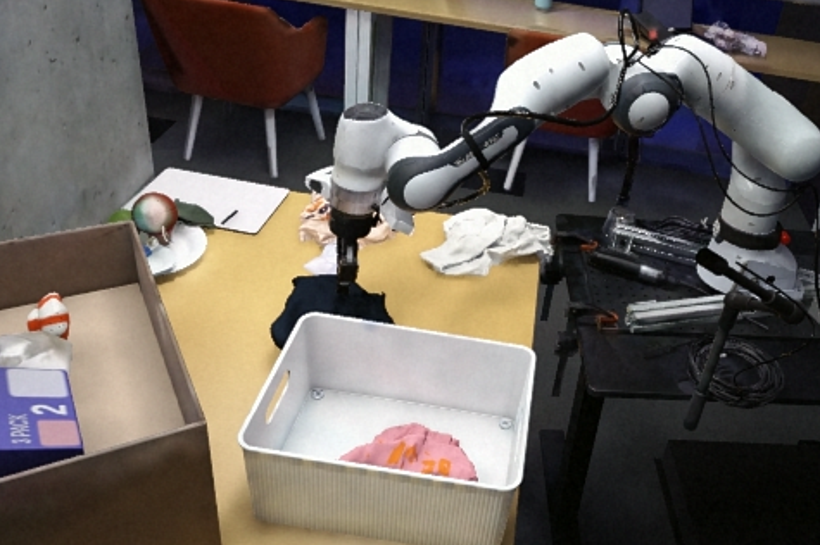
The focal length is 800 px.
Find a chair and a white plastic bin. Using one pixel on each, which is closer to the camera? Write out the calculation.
Chair: pixel (204, 37), depth ≈ 297.2 cm
White plastic bin: pixel (441, 378), depth ≈ 133.5 cm
Compare the depths: 133.5 < 297.2
Closer: white plastic bin
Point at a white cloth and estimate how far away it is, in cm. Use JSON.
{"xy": [494, 235], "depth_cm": 176.9}
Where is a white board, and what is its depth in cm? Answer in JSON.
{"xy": [228, 195], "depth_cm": 182.9}
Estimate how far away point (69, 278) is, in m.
1.249
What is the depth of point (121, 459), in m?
0.904
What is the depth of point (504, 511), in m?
1.083
